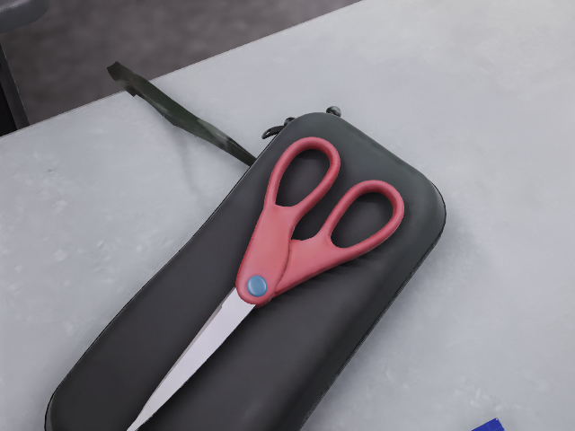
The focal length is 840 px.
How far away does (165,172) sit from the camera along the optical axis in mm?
505

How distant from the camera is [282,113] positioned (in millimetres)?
521

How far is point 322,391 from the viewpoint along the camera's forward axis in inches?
16.36

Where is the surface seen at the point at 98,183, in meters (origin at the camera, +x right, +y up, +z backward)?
(-0.113, 0.019, -0.503)

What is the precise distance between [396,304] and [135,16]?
1.136 meters

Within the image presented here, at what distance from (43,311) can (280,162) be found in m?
0.160

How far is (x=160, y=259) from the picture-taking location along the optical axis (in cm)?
48.3

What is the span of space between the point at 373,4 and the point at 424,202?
0.178 meters

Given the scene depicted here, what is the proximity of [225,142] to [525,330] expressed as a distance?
19.8 cm

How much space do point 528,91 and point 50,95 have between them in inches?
41.44

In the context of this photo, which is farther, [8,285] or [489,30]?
[489,30]

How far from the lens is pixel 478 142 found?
0.512 meters

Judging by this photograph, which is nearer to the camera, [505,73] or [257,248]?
[257,248]

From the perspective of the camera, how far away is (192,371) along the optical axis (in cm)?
39.1

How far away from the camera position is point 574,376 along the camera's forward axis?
0.452 m

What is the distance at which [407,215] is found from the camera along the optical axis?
1.418 ft

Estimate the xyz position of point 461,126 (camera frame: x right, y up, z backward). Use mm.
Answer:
(107, 55, -516)

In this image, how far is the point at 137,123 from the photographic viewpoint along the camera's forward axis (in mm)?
520

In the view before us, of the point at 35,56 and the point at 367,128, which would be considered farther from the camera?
the point at 35,56

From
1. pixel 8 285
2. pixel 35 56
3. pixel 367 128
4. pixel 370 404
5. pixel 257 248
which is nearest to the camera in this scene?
pixel 257 248

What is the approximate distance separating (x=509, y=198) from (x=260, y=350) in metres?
0.187

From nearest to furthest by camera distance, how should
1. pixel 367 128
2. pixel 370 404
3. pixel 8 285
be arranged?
1. pixel 370 404
2. pixel 8 285
3. pixel 367 128

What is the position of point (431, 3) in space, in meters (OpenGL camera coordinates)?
(0.095, 0.140, -0.555)
